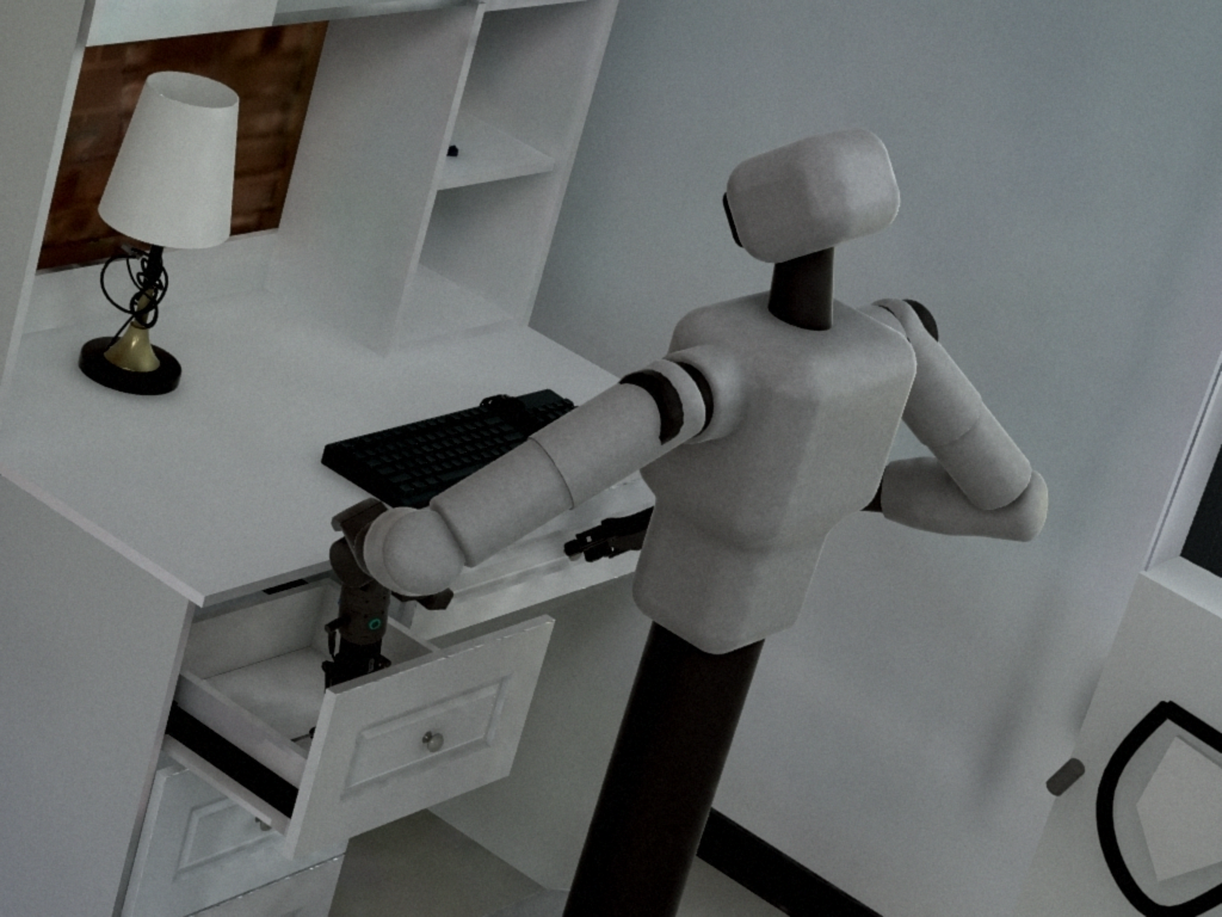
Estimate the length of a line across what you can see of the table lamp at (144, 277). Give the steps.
True span ≈ 39.7 cm
Opposite edges: (107, 387), (211, 80)
Apparent span = √((211 - 107)² + (387 - 80)²) = 324 px
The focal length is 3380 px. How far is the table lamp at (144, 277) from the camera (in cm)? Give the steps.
Distance = focal length · true span / apparent span = 3380 · 39.7 / 324 = 414.2 cm
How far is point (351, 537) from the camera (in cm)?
373.6
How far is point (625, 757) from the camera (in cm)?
389.5
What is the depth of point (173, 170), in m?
4.027
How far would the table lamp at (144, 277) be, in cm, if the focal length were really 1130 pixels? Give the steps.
Distance = focal length · true span / apparent span = 1130 · 39.7 / 324 = 138.5 cm
